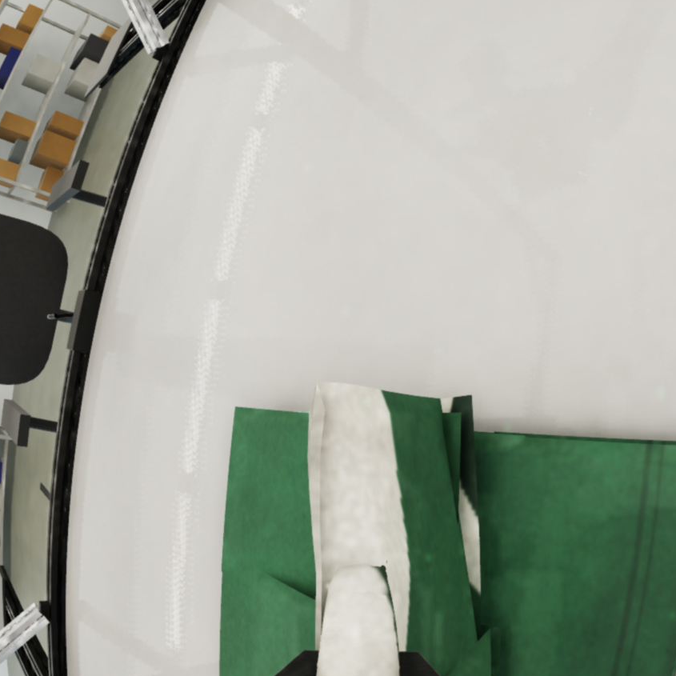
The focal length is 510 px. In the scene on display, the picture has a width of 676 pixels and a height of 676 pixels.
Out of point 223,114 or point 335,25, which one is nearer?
point 335,25

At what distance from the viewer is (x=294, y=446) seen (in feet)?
0.689

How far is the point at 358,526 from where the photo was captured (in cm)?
9.5

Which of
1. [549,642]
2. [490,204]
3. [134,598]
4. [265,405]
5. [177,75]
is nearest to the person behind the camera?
[549,642]

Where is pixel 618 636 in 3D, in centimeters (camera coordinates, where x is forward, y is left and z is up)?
(11.6, -8.1, -8.7)

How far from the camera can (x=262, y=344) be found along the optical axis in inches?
10.68

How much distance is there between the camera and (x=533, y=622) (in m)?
0.135

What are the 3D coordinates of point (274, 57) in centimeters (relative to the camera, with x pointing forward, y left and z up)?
(34.4, 5.1, 21.0)

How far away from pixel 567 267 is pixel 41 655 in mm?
712

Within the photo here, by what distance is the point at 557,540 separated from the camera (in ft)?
0.450

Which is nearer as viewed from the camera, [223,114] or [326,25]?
[326,25]

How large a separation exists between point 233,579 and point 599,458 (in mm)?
177

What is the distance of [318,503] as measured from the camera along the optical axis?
0.094 metres

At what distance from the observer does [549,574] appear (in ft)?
0.446

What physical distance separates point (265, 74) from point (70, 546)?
464 mm

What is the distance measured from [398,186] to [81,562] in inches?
17.01

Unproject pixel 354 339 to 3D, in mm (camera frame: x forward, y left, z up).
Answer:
(226, -7, -1)

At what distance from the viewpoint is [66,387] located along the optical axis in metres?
0.454

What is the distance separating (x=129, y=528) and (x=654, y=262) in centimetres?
37.1

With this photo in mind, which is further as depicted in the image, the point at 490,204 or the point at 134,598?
the point at 134,598

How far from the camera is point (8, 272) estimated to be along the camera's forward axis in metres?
1.225

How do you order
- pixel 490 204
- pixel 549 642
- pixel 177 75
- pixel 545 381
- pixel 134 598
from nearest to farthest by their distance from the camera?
1. pixel 549 642
2. pixel 545 381
3. pixel 490 204
4. pixel 134 598
5. pixel 177 75

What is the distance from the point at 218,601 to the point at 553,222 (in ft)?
0.839
